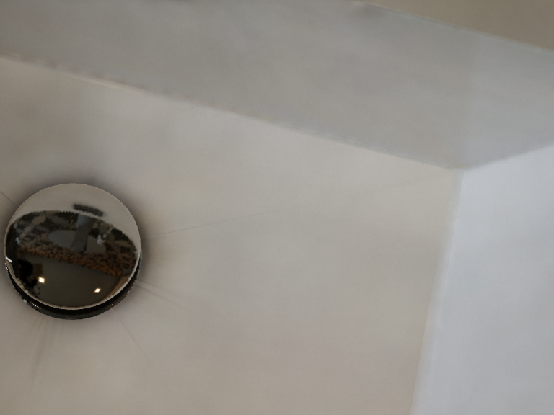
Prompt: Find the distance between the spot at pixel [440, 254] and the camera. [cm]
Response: 65.0 centimetres

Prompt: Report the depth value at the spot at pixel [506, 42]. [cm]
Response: 56.0 centimetres

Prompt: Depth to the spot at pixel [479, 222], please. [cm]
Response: 64.2 centimetres

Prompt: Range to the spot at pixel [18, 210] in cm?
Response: 61.8 centimetres

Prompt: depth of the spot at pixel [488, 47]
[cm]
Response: 56.6 centimetres

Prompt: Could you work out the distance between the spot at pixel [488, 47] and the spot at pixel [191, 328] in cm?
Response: 20.4 centimetres

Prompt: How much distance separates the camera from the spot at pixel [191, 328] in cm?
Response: 62.2 centimetres

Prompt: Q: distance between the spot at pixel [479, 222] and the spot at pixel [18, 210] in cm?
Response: 23.7 centimetres

